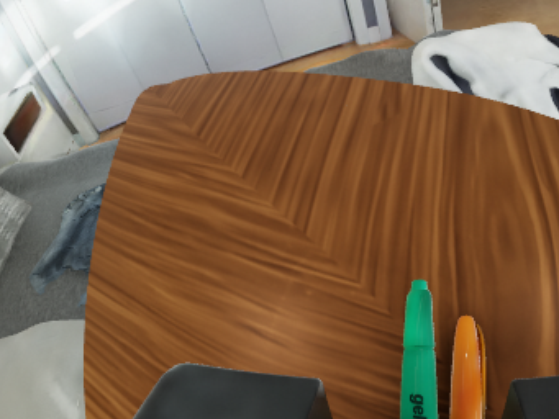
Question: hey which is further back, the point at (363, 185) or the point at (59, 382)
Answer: the point at (59, 382)

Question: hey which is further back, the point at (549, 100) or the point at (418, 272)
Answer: the point at (549, 100)

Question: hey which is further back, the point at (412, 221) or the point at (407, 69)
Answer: the point at (407, 69)

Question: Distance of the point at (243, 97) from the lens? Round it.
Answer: approximately 0.35 meters

